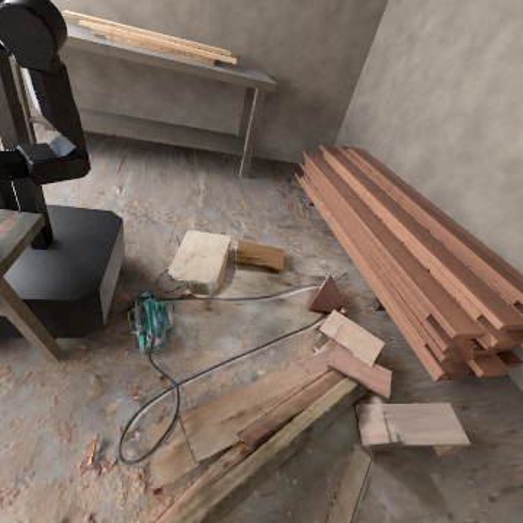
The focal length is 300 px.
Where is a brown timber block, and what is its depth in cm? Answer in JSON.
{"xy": [249, 256], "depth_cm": 177.0}
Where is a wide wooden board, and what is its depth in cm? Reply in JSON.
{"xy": [243, 406], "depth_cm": 104.8}
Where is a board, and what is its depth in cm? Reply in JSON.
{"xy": [220, 465], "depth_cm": 93.7}
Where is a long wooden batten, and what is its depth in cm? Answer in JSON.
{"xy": [207, 504], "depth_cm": 81.8}
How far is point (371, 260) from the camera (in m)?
1.78
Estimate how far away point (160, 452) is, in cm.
88.9
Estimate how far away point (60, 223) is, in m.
1.32
